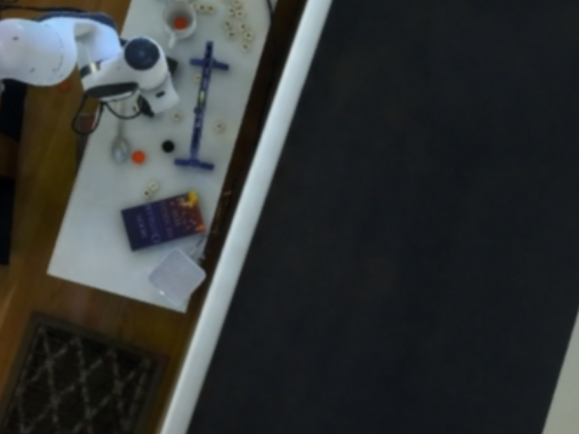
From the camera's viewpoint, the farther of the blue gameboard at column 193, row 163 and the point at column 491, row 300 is the point at column 491, row 300.
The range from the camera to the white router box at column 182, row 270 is 2.02 metres.
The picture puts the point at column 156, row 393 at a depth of 2.80 metres.
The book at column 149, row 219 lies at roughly 2.19 metres from the camera.
